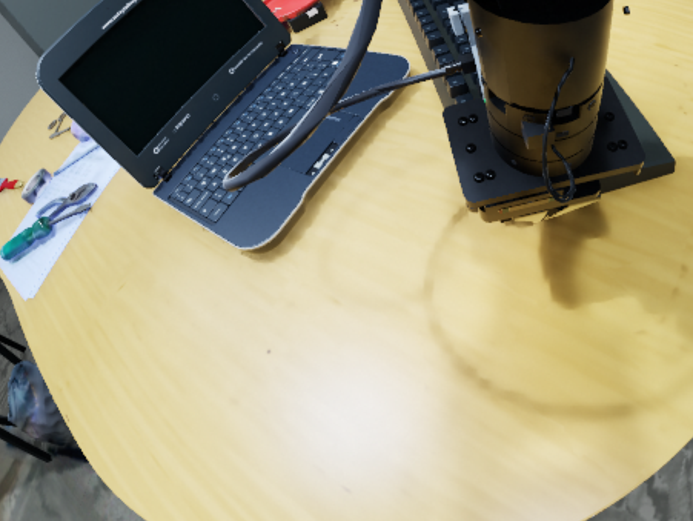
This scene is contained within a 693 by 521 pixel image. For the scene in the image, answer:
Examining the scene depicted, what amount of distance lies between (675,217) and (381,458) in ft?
0.903

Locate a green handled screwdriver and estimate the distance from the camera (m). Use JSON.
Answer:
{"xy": [42, 232], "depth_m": 0.577}

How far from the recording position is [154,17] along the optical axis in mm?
441

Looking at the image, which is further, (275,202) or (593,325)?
(275,202)

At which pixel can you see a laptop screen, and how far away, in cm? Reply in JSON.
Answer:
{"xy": [189, 119], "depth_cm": 49.2}

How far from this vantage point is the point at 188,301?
0.417m

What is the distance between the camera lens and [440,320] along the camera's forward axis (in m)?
0.318

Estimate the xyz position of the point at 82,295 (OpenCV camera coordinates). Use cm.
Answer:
(-31.5, 4.2, 49.0)

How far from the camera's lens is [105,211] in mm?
563

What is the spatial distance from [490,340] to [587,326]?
0.067 meters

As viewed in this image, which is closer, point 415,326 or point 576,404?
point 576,404

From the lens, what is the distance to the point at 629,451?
8.87 inches

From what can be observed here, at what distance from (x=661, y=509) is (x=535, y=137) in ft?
3.158

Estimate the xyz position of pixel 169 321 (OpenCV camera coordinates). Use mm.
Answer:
(-167, 58, 413)

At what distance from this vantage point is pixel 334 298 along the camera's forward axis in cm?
36.0

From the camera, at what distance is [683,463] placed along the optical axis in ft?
2.406

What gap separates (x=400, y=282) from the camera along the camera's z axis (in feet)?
1.136

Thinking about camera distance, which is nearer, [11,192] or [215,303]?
[215,303]

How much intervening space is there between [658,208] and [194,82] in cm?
48.5
